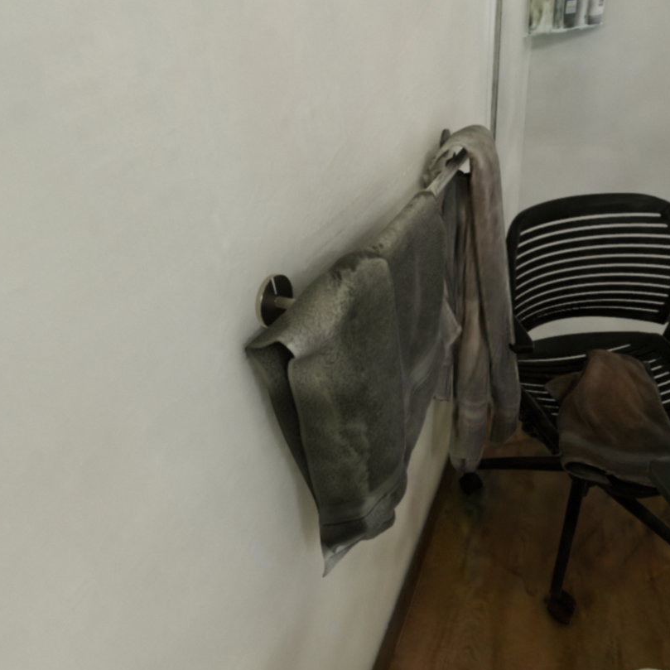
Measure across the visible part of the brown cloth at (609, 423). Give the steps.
True size ≈ 26.3 cm
Edges: (583, 368), (639, 484)
Size in the image = √((639 - 583)² + (484 - 368)²) = 129 px
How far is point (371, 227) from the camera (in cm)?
64.5
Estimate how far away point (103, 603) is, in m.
0.323
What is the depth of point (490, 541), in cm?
128.7
